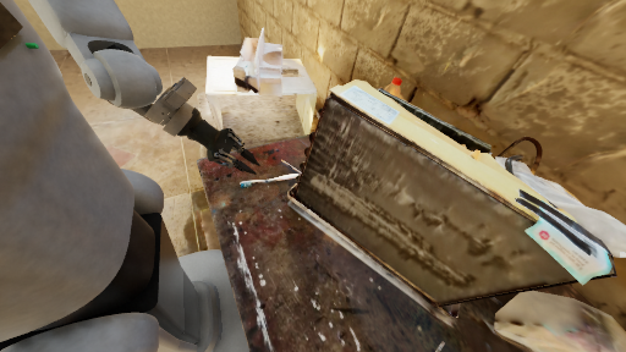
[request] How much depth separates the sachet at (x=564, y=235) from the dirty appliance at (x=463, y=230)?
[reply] 65 millimetres
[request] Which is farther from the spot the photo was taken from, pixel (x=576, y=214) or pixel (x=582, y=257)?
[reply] Pixel (x=576, y=214)
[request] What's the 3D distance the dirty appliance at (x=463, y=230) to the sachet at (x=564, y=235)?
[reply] 94 millimetres
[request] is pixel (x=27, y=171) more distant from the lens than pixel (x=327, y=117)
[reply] Nope
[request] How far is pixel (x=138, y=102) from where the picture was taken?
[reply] 359 millimetres
